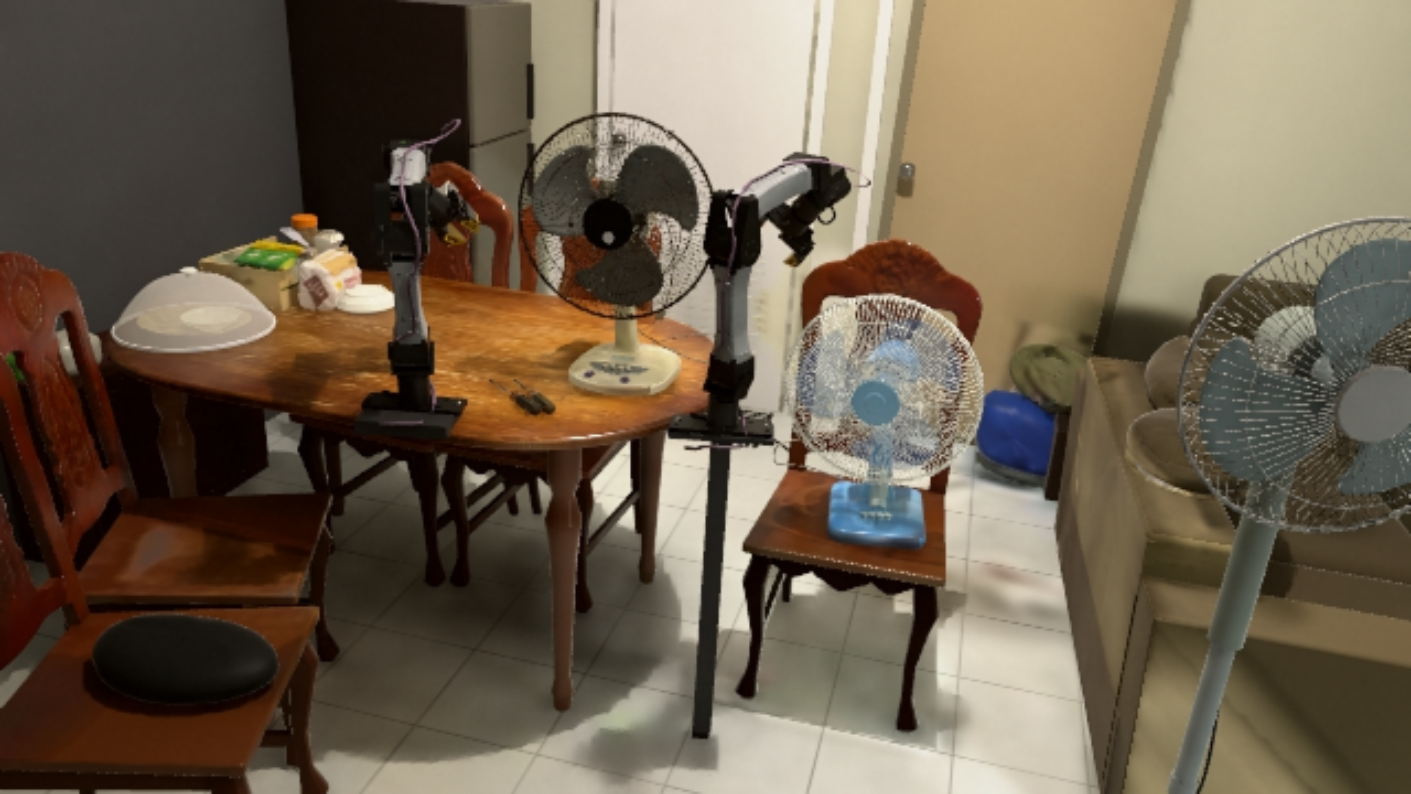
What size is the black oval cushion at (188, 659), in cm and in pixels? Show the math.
Physical span ≈ 29.9 cm
Opposite edges: (92, 659), (277, 659)
Span in the image = 277 - 92 = 185 px
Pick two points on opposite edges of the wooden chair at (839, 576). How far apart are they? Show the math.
Physical span ≈ 41.8 cm
Opposite edges: (749, 559), (936, 595)
Span in the image = √((936 - 749)² + (595 - 559)²) = 190 px
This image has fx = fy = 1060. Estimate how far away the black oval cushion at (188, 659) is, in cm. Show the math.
Distance from the camera = focal length × physical span / span in the image = 1060 × 29.9 / 185 = 171.3 cm
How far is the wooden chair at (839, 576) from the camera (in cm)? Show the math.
Distance from the camera = focal length × physical span / span in the image = 1060 × 41.8 / 190 = 233.2 cm
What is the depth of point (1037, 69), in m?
3.467
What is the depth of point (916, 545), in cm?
236.4
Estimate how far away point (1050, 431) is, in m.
3.610
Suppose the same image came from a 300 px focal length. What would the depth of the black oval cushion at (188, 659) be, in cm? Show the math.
Distance from the camera = focal length × physical span / span in the image = 300 × 29.9 / 185 = 48.5 cm
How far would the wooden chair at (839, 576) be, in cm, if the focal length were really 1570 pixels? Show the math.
Distance from the camera = focal length × physical span / span in the image = 1570 × 41.8 / 190 = 345.4 cm
